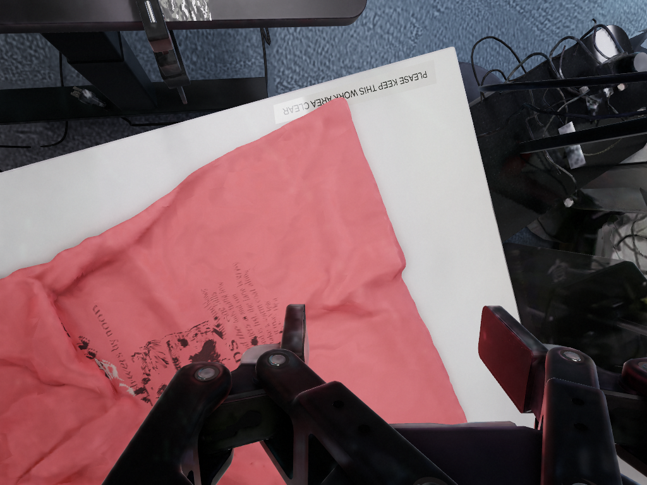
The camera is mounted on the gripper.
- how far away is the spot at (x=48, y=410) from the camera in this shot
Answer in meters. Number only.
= 0.398
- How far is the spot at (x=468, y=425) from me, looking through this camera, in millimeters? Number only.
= 97
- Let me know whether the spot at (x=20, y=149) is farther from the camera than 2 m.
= No.
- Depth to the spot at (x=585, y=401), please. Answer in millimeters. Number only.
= 93
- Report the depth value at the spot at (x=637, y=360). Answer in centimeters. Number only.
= 11.8
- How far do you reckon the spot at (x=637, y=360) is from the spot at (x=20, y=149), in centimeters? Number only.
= 123.8
